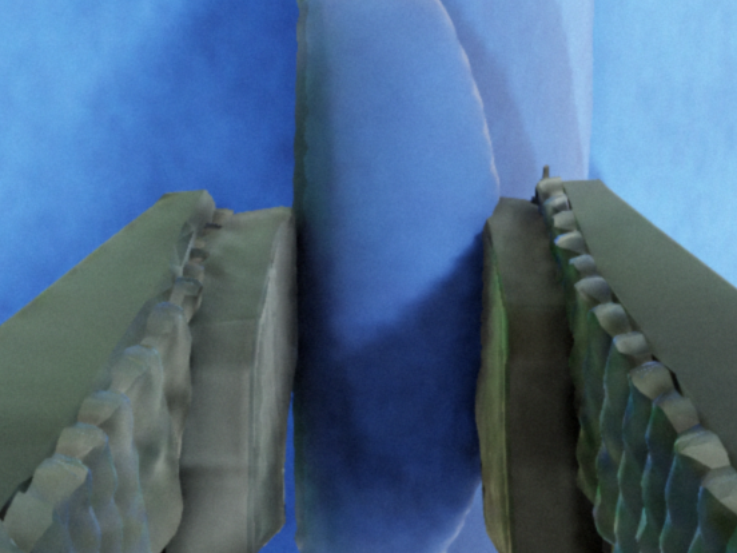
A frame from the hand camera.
what depth is the spot at pixel x=139, y=249 at
A. 7.8 centimetres
B. 21.9 centimetres
C. 11.0 centimetres
D. 15.6 centimetres
-> A. 7.8 centimetres
How far does the spot at pixel x=705, y=28 sit from the spot at pixel x=204, y=524?
A. 11.7 centimetres
B. 3.1 centimetres
C. 6.0 centimetres
-> A. 11.7 centimetres
So is the spot at pixel x=82, y=541 further from the camera than 7 centimetres, would you say?
A. Yes
B. No
-> B. No
